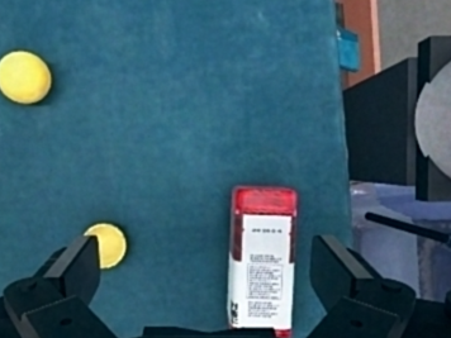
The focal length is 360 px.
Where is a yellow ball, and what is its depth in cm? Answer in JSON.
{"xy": [19, 86], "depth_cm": 35.3}
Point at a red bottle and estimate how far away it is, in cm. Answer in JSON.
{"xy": [264, 231], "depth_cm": 34.2}
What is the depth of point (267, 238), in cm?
34.3
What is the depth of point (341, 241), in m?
0.40
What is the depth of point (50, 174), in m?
0.40
